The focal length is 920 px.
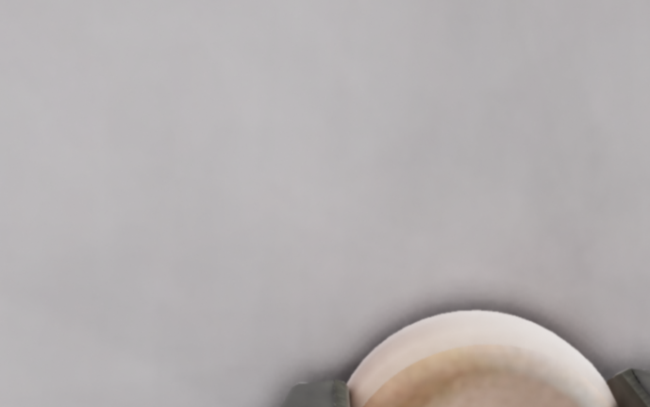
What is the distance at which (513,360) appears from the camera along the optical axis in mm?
75

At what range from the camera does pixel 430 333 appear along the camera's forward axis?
0.078 metres

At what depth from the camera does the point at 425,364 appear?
0.075 m

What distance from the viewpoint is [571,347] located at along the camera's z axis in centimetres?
7.9

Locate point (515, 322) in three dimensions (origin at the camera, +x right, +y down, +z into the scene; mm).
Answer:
(16, 10, 79)

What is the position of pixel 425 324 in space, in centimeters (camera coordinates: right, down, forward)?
(0.9, 1.1, 8.1)

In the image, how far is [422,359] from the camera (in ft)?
0.248

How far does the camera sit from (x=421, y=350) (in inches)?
2.99

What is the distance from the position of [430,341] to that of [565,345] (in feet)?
0.040

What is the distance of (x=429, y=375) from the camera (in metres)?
0.075

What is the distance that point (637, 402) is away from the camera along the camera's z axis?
2.87 inches

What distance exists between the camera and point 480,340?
0.248 feet

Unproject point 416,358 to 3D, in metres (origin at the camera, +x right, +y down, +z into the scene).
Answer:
(0.008, 0.013, 0.076)
